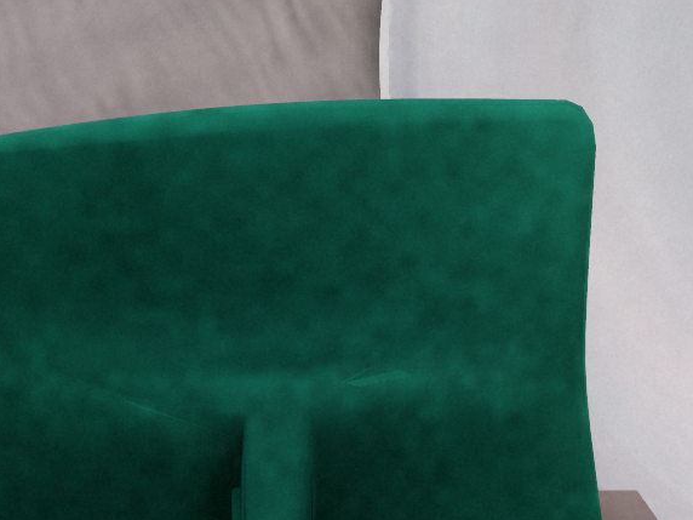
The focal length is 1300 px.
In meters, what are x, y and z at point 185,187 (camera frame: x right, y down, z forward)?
(-0.012, -0.006, 0.099)

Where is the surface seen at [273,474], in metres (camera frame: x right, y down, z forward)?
(-0.006, 0.016, 0.101)

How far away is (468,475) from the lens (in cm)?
10.7

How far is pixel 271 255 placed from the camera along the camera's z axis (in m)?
0.10

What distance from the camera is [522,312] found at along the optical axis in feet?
0.35

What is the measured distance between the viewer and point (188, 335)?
10.2 centimetres

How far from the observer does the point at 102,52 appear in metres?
0.19

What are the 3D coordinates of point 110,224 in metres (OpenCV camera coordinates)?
(-0.018, -0.003, 0.100)

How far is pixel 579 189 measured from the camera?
0.346 ft

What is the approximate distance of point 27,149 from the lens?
100 millimetres

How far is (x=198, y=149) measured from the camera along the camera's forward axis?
0.10m

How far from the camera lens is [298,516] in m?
0.10
